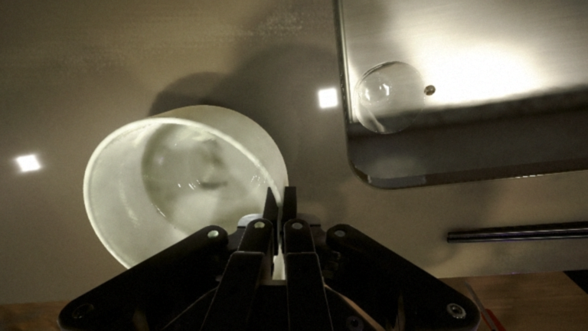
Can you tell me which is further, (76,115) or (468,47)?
(468,47)

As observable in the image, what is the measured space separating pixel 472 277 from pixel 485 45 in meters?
1.386

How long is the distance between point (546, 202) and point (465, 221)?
0.189ft

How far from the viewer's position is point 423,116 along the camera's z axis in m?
0.373

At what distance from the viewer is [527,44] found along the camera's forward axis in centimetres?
33.7

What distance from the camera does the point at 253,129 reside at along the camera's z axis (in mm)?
164

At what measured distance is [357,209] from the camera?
0.232 meters

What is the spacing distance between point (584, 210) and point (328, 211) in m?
0.194

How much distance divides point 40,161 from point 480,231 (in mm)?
368

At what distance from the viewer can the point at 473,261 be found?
0.793ft

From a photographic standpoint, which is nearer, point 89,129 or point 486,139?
point 89,129

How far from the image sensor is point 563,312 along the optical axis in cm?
140.4

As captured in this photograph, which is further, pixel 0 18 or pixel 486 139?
pixel 486 139

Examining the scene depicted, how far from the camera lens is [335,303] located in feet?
0.293

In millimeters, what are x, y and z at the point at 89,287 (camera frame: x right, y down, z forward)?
(-213, 127, 294)

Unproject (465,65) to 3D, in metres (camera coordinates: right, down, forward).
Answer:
(0.212, -0.124, 0.350)

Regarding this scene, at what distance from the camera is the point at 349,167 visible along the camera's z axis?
0.715ft
